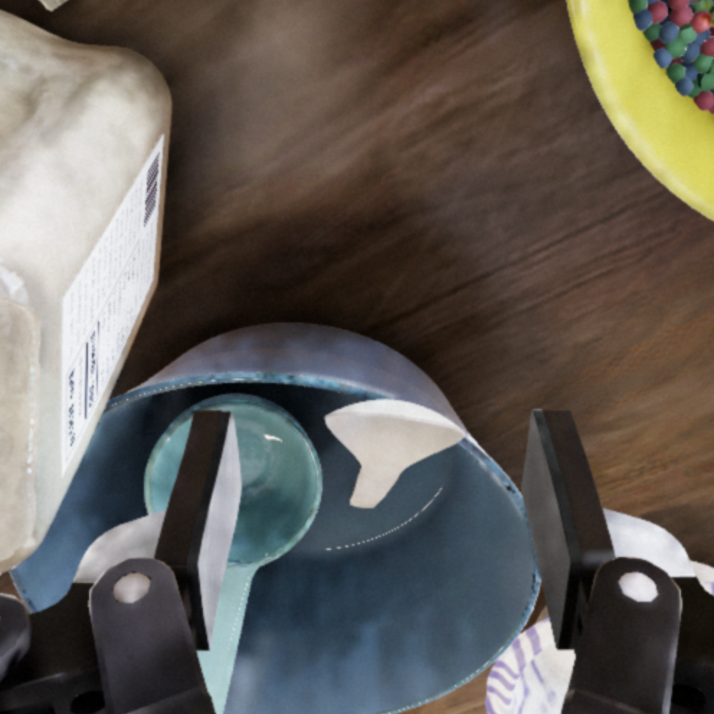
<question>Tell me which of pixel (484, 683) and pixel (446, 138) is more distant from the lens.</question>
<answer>Of pixel (484, 683) and pixel (446, 138), the one farther from the camera is pixel (484, 683).</answer>
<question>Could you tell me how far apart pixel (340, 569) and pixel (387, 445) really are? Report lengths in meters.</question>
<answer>Pixel (340, 569) and pixel (387, 445) sit about 0.131 meters from each other.</answer>
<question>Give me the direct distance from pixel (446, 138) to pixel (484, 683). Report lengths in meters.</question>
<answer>Straight-line distance, pixel (446, 138) to pixel (484, 683): 0.289 meters.</answer>
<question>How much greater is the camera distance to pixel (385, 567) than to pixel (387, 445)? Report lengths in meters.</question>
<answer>Seen from the camera, pixel (385, 567) lies further off than pixel (387, 445) by about 0.105 meters.</answer>
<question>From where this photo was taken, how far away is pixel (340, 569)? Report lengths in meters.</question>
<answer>The camera is separated from pixel (340, 569) by 0.360 meters.</answer>
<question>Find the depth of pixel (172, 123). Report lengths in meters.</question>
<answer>Pixel (172, 123) has a depth from the camera of 0.253 meters.</answer>
